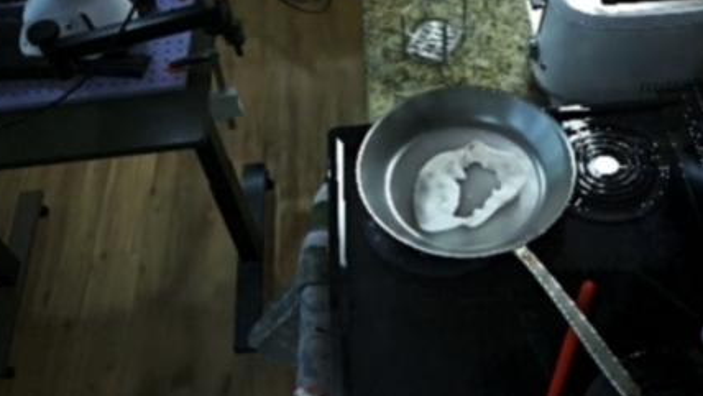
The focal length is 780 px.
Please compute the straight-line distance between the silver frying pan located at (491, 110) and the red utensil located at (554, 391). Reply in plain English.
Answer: ~1.5 ft
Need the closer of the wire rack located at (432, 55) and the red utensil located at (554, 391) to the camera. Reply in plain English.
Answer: The red utensil.
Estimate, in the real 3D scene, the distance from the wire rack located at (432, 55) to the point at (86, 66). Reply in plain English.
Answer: I'd say 2.1 ft.
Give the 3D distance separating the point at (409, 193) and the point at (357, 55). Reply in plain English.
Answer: ~5.3 ft
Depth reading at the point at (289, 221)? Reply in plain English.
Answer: Roughly 7.6 ft.
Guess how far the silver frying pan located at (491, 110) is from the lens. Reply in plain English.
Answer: 4.0 ft or so.
